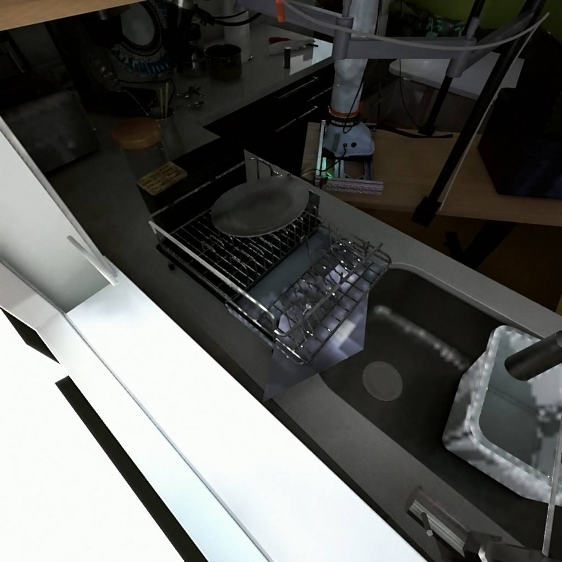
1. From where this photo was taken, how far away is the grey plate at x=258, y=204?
0.697 m
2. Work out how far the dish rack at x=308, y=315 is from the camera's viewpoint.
0.551 m
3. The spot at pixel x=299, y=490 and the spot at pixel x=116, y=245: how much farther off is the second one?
0.444 m
